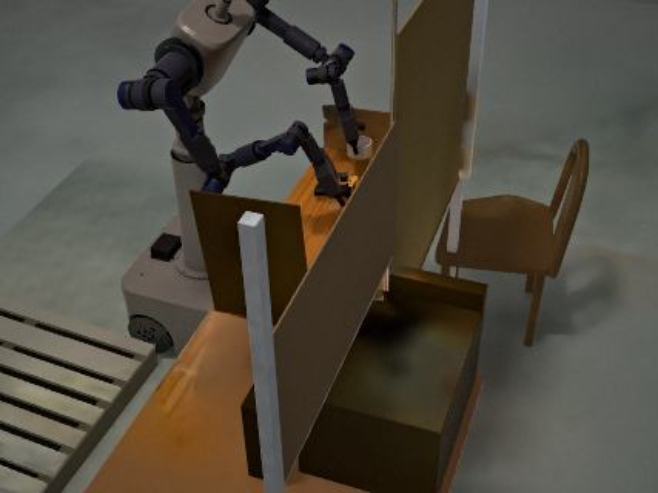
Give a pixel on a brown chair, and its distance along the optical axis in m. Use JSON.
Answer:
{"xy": [515, 228], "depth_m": 3.417}

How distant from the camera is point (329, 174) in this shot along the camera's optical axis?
103.43 inches

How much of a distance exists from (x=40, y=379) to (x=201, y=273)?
0.708 metres

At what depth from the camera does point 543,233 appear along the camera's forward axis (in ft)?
11.130

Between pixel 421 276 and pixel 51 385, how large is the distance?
173.1 centimetres

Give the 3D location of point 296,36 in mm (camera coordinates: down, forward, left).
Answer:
(-754, 3159, 116)

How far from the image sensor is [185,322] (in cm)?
330.5

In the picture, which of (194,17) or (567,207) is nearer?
(194,17)

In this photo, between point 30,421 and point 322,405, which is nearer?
point 322,405

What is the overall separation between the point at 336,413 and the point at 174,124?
108.4cm

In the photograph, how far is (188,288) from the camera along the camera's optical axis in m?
3.330

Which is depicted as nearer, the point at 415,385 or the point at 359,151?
the point at 415,385

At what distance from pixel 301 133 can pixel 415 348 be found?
81.6cm

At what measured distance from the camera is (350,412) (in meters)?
1.917

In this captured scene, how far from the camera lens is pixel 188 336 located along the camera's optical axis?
334.8cm

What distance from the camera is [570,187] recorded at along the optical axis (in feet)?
10.614

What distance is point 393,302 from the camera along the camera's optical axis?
218.0cm

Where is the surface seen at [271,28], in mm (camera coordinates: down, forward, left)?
(-786, 3178, 205)
